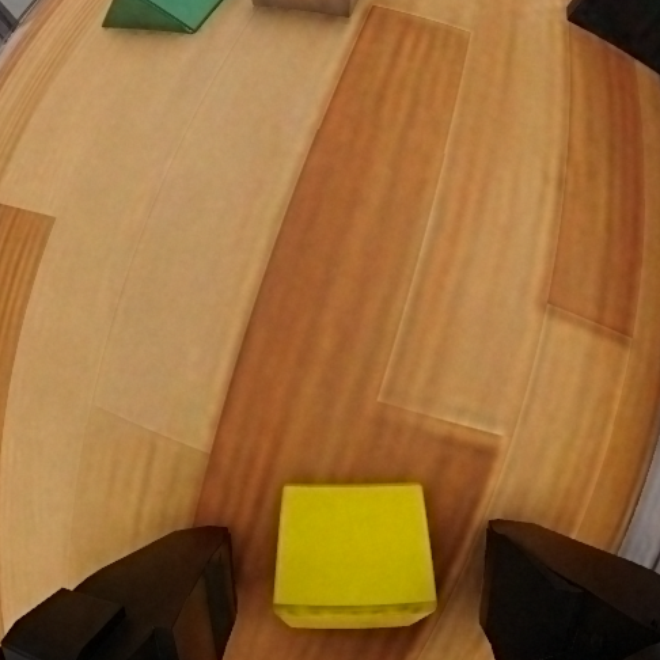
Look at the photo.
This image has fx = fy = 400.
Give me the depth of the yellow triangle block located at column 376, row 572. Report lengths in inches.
2.4 in
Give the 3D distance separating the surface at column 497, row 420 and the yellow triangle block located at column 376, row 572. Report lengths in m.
0.040 m
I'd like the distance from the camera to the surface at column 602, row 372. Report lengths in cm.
7.9 cm
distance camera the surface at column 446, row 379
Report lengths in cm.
7.9 cm
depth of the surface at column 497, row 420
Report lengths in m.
0.078 m
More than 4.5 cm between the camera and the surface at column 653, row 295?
yep
